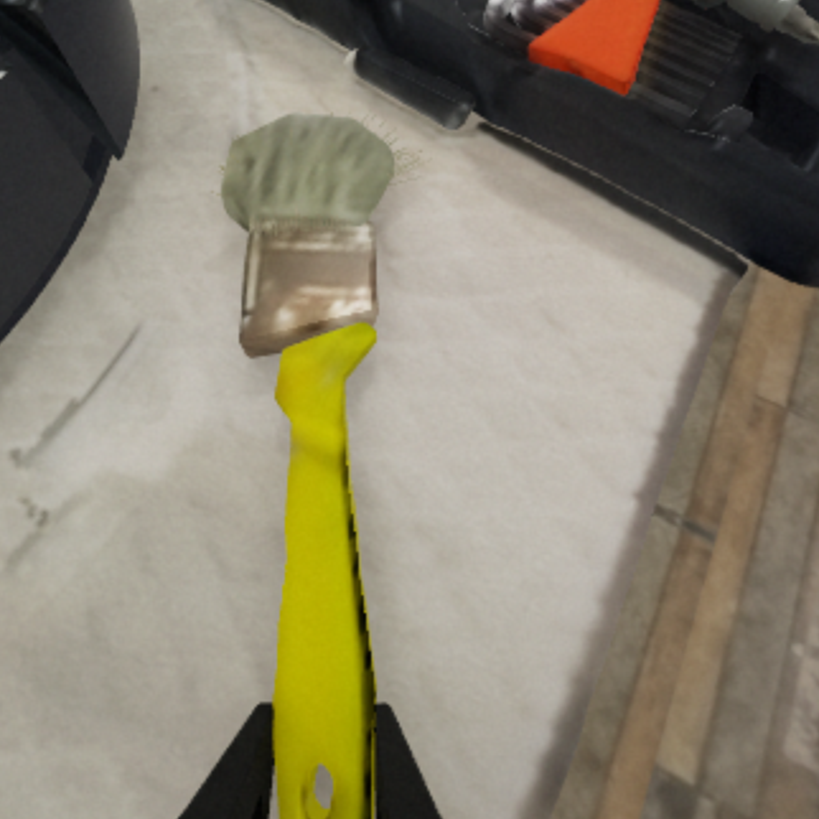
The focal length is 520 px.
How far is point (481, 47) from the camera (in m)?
0.161
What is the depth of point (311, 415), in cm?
13.0
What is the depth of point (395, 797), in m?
0.078
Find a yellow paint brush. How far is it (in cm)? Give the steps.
Location: (311, 301)
Edges: (279, 813), (316, 114)
Span in pixels = √((316 - 279)² + (813 - 114)²) = 700 px
Physical span ≈ 17.5 cm
Distance from the camera = focal length × physical span / span in pixels = 520 × 17.5 / 700 = 13.0 cm
